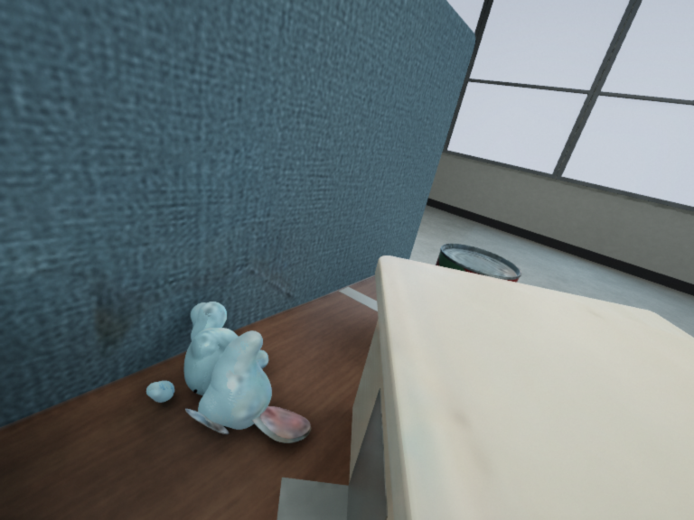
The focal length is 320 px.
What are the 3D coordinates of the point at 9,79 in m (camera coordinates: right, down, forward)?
(-0.118, -0.063, 0.112)

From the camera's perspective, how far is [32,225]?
0.132 meters

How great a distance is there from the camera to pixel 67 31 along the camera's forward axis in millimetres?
118

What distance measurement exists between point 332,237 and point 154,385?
18.1 centimetres

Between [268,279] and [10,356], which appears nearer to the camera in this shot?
[10,356]

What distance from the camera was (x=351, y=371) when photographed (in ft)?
0.745

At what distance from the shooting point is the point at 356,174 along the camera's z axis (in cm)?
28.6

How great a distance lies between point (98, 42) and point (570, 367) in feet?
0.690

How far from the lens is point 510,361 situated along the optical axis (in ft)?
0.330

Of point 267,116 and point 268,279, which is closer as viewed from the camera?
point 267,116

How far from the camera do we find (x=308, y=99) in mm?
213

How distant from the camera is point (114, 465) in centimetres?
14.3

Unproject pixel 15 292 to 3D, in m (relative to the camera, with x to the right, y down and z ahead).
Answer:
(-0.141, 0.014, 0.136)

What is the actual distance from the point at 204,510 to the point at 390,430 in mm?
112

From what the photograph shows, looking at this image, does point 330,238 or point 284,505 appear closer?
point 284,505

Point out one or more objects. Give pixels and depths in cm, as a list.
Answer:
- blue plush toy (224, 363): 16.0 cm

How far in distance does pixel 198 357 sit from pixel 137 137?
0.373 feet

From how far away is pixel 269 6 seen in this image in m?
0.170
